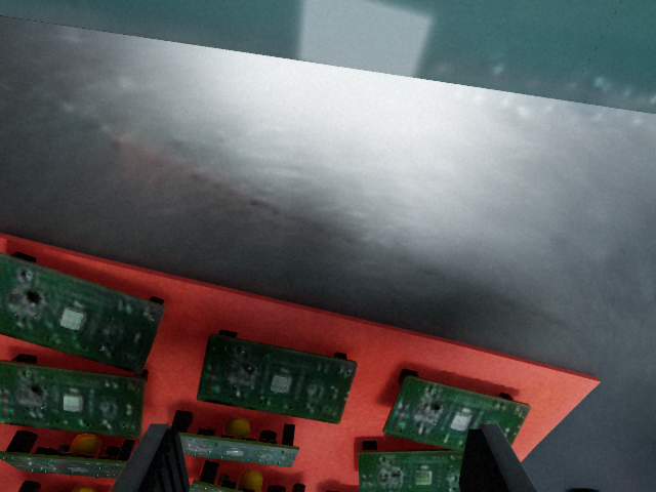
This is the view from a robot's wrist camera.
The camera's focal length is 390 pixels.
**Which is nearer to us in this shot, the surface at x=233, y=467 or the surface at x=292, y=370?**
It looks like the surface at x=292, y=370 is nearer.

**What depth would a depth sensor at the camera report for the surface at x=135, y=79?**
Somewhere near 11.1 cm.

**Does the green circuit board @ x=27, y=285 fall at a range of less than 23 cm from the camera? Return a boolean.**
true

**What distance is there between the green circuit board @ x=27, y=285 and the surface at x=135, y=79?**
Somewhere around 7.7 cm.

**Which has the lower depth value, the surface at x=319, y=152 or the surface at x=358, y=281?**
It looks like the surface at x=319, y=152 is nearer.

